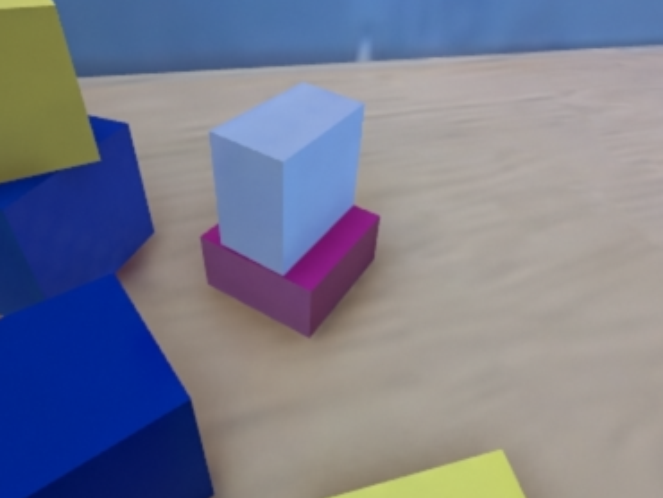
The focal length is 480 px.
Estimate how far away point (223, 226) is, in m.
0.101
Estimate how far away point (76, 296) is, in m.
0.073
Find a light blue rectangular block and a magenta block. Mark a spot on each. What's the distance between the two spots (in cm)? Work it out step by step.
Light blue rectangular block: at (287, 160), depth ≈ 8.3 cm
Magenta block: at (235, 274), depth ≈ 10.8 cm
Offset across the image ≈ 2.9 cm
Depth offset = 10.8 − 8.3 = 2.5 cm
Straight-line distance = √(offset across the image² + depth offset²) = √(2.9² + 2.5²) = 3.8 cm
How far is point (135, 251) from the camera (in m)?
0.121
